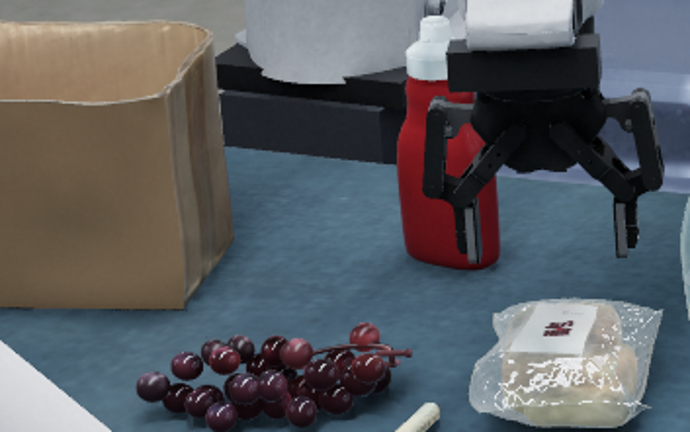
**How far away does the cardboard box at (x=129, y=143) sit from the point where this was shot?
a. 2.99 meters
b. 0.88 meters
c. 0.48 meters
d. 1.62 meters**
a. 2.99 meters

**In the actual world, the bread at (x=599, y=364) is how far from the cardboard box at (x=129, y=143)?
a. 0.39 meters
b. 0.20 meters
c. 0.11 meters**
a. 0.39 meters

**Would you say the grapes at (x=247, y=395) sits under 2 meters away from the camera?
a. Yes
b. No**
b. No

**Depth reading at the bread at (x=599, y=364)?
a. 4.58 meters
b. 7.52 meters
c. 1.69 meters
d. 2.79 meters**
d. 2.79 meters

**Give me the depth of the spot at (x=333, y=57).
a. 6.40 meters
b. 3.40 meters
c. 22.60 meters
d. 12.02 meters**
b. 3.40 meters

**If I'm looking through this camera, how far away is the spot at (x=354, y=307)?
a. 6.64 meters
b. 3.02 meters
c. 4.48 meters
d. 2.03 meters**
b. 3.02 meters

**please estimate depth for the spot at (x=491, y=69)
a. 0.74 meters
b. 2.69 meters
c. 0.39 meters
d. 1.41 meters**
b. 2.69 meters

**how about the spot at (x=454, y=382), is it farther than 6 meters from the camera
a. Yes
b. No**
b. No

